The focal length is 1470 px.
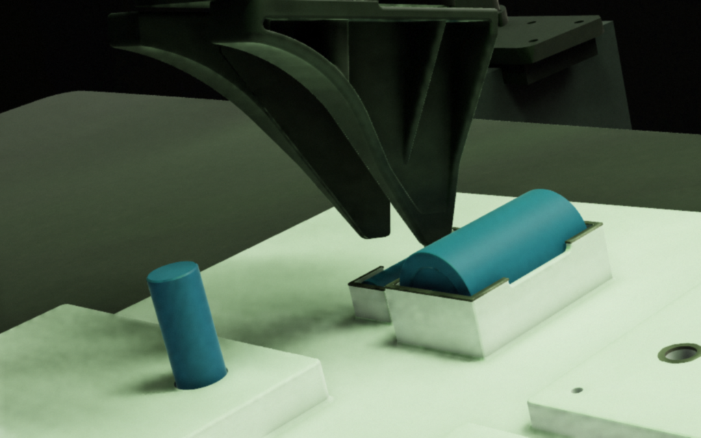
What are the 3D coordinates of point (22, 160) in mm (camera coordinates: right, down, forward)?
(-205, -37, 920)

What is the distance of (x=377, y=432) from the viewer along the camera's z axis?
1.376ft

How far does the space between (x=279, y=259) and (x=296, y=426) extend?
16.4 cm

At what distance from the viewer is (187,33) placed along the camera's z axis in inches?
18.21

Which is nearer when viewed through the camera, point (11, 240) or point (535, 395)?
point (535, 395)

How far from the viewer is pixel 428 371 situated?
0.452 m

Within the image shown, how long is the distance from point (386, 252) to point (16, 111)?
59.3 cm

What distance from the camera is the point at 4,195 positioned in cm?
84.0

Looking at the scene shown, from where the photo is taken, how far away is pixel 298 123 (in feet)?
1.612

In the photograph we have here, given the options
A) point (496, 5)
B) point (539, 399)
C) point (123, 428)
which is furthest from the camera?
point (496, 5)

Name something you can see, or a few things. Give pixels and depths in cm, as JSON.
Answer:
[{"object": "blue short cylinder", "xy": [174, 299], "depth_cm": 43.7}]

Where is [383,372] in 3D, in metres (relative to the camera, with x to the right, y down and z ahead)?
(0.010, 0.048, 0.460)

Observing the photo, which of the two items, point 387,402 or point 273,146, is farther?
point 273,146

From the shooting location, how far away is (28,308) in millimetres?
626

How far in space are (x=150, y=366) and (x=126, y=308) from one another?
0.109 meters

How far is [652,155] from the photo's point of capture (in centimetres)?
63.4

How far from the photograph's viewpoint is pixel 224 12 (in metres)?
0.418

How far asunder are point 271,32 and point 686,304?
146 mm
